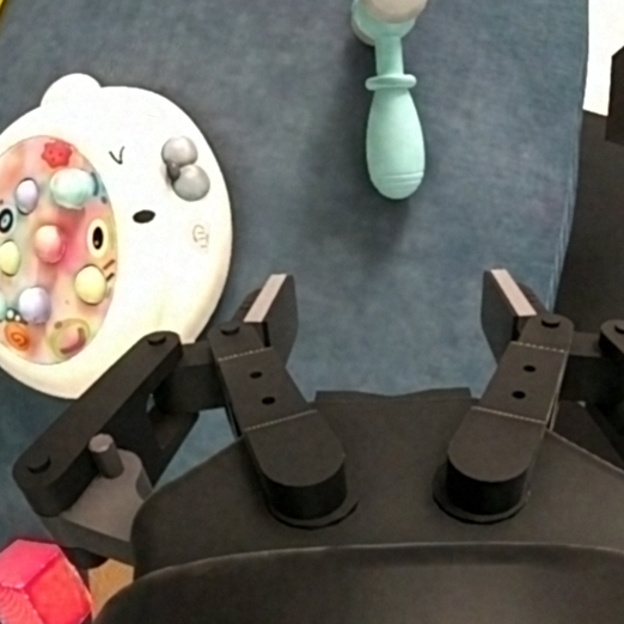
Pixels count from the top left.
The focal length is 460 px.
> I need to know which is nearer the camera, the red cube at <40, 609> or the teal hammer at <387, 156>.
teal hammer
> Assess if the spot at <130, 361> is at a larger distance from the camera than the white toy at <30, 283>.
No
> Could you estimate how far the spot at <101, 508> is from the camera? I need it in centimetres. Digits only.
7.3
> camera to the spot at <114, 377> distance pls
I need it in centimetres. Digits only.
9.9
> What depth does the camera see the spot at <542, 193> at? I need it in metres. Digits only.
0.244
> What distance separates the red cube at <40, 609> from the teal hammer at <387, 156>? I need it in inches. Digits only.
17.1
